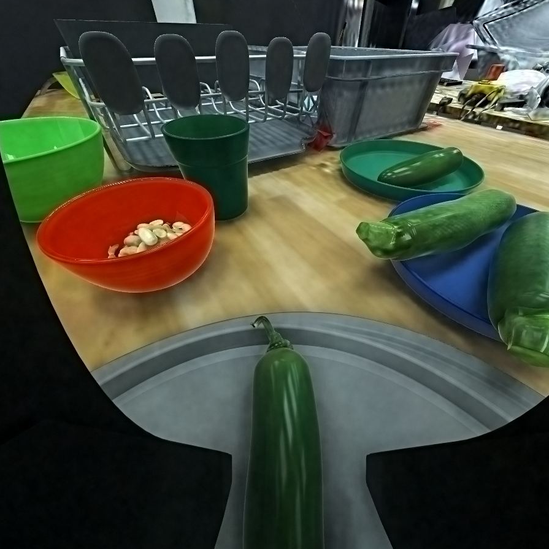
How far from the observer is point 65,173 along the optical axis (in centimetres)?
22.2

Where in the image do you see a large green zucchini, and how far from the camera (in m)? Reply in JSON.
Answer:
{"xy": [445, 222], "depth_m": 0.153}

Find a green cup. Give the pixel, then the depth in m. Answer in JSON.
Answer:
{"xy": [203, 163], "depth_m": 0.195}

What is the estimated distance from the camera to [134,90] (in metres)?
0.23

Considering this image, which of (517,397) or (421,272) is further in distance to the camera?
(421,272)

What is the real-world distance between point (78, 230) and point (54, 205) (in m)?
0.10

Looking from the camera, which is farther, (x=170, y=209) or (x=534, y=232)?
(x=170, y=209)

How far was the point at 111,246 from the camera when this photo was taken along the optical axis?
7.69 inches

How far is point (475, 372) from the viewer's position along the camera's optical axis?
4.70 inches

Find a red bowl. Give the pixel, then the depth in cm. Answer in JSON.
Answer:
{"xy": [108, 210], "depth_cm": 19.7}

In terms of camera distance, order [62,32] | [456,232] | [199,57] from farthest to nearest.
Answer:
[62,32], [199,57], [456,232]

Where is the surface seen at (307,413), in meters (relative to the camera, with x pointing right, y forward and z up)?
(0.014, 0.091, -0.058)

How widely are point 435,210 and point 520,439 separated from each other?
0.551 ft

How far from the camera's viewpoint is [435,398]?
0.391ft

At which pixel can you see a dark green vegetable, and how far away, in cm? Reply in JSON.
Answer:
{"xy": [277, 414], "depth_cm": 9.0}

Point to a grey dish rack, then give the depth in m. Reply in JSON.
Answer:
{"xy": [280, 77], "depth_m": 0.290}

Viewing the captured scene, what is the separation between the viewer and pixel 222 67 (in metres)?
0.25

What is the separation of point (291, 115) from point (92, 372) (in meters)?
0.40

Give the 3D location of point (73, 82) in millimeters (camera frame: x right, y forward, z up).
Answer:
(-217, 259, 209)

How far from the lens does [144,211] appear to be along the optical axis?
212 mm

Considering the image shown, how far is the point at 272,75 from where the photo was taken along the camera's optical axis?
28.4 cm

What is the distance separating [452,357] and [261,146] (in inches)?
14.14
